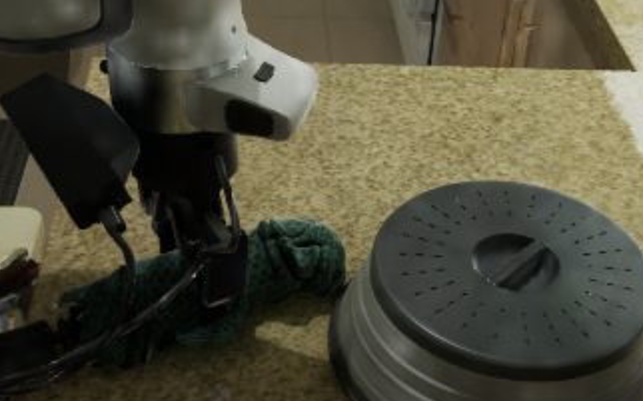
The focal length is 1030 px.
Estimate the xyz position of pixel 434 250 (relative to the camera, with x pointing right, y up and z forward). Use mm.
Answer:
(83, -37, 756)

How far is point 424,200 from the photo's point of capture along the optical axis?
2.645 ft

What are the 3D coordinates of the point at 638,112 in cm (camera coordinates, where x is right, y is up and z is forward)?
(34.3, 9.6, 108.7)

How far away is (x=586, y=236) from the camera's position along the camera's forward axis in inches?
30.65

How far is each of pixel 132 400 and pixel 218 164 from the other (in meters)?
0.19

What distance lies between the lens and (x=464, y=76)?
3.704 feet

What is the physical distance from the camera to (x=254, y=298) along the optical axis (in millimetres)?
800

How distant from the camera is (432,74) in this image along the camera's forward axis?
44.44 inches

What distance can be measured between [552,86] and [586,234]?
0.38 m

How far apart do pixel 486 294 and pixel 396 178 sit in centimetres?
26.9

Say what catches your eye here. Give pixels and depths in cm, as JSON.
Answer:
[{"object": "gray collapsible microwave cover", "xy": [530, 338], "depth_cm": 68.6}]

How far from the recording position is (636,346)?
2.291 ft

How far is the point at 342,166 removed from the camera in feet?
3.22

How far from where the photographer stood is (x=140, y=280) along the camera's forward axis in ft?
2.51
